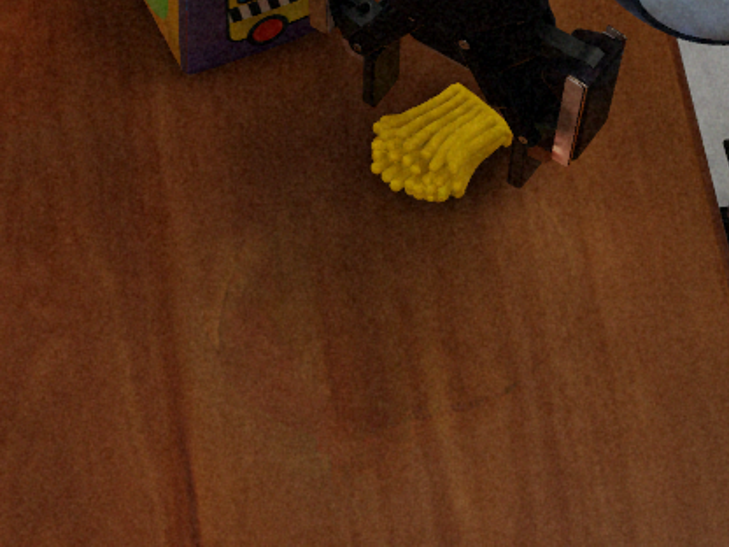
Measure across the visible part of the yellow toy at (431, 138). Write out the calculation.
Physical span ≈ 4.3 cm
Edges: (403, 112), (471, 176)
Apparent span = √((471 − 403)² + (176 − 112)²) = 93 px
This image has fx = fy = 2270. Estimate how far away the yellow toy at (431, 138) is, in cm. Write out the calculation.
Distance = focal length × physical span / apparent span = 2270 × 4.3 / 93 = 105.0 cm
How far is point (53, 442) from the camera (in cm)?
95.9
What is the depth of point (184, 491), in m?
0.950
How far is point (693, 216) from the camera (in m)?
1.044
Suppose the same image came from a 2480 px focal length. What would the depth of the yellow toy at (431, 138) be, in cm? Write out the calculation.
Distance = focal length × physical span / apparent span = 2480 × 4.3 / 93 = 114.7 cm
